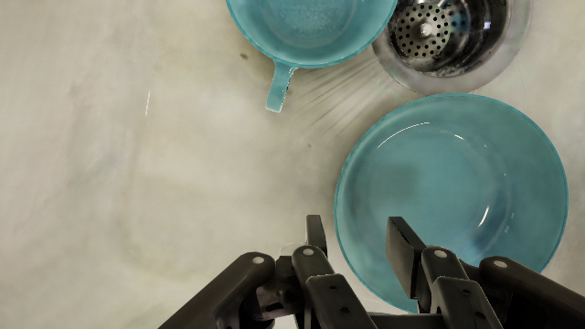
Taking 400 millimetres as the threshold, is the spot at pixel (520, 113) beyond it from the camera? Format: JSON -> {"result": false}
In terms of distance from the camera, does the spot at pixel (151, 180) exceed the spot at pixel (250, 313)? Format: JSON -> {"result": true}
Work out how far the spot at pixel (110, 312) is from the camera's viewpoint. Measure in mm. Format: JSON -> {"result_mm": 222}
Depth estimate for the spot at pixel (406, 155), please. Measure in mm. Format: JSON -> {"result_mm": 246}
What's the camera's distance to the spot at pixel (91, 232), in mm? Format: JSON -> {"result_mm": 243}
